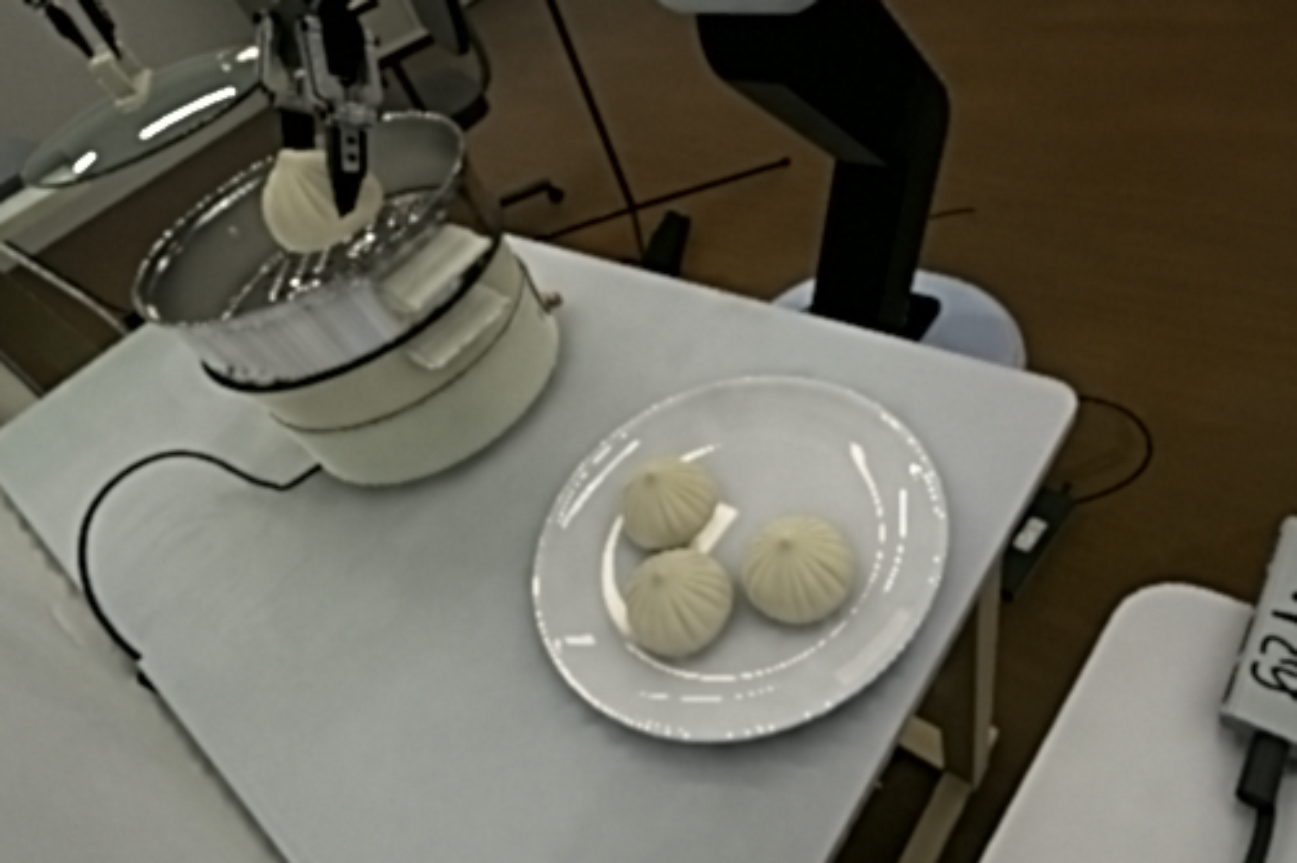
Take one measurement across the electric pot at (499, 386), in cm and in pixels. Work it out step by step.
True size ≈ 26.0 cm
Edges: (323, 466), (552, 315)
Size in pixels = sqrt((552 - 323)^2 + (466 - 315)^2) = 274 px
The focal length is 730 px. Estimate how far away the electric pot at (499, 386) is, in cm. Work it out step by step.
Distance from the camera = focal length * true size / size in pixels = 730 * 26.0 / 274 = 69.3 cm
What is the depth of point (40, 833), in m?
0.359
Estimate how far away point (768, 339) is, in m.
0.699
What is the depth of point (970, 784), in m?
1.080
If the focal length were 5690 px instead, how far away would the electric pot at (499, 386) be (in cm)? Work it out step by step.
Distance from the camera = focal length * true size / size in pixels = 5690 * 26.0 / 274 = 539.9 cm
